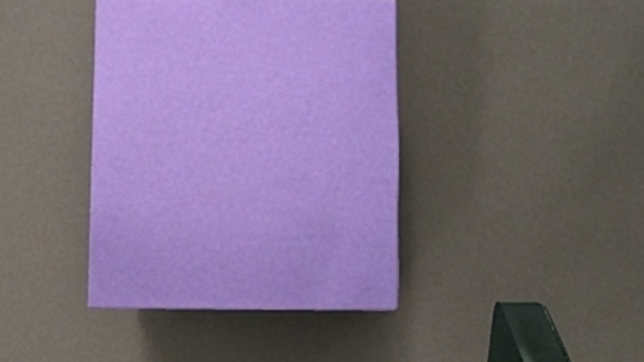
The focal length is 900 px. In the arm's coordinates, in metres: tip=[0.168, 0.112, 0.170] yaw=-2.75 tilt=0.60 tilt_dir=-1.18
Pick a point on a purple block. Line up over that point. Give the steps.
Purple block: at (285, 102)
Going straight down, the gripper lands at: (248, 310)
Gap right in the picture ≈ 0.010 m
Gap up in the picture ≈ 0.041 m
Picture right, in the arm's axes = (cos(yaw), sin(yaw)) = (cos(-2.75), sin(-2.75)) = (-0.924, -0.382)
Picture up, in the arm's axes = (-sin(yaw), cos(yaw)) = (0.382, -0.924)
Move = gap right * picture right + gap up * picture up = 0.010 * (-0.924, -0.382) + 0.041 * (0.382, -0.924) = (0.006, -0.042) m
New position = tip + move = (0.168, 0.112) + (0.006, -0.042) = (0.174, 0.070) m
Length of the move = sqrt(0.006^2 + (-0.042)^2) = 0.042 m
Lined up already (within 0.02 m)? 0.042 >= 0.02, so no
